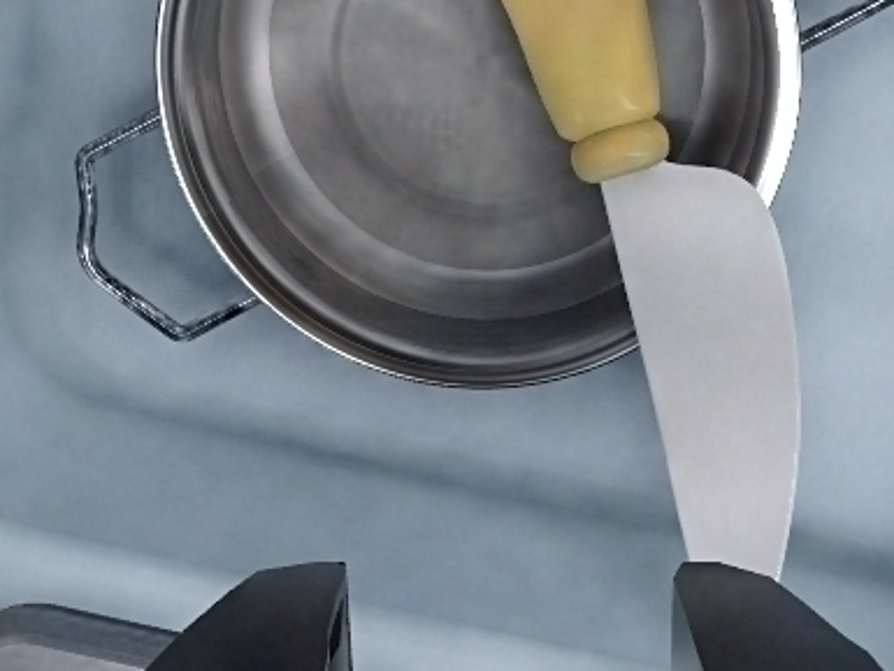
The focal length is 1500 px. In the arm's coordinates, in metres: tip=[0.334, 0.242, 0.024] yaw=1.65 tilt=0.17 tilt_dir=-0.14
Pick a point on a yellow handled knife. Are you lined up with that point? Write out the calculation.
Yellow handled knife: pixel (709, 358)
Spot straight below the gripper: (539, 353)
Error right in the image ≈ 0.028 m
Error up in the image ≈ 0.012 m
Image right, in the arm's axes = (cos(yaw), sin(yaw)) = (cos(1.65), sin(1.65)) = (-0.079, 0.997)
Image up, in the arm's axes = (-sin(yaw), cos(yaw)) = (-0.997, -0.079)
Move = error right * image right + error up * image up = 0.028 * (-0.079, 0.997) + 0.012 * (-0.997, -0.079) = (-0.014, 0.027) m
New position = tip + move = (0.334, 0.242) + (-0.014, 0.027) = (0.320, 0.269) m
Length of the move = sqrt((-0.014)^2 + 0.027^2) = 0.030 m
Lined up (within 0.02 m)? 0.030 >= 0.02, so no
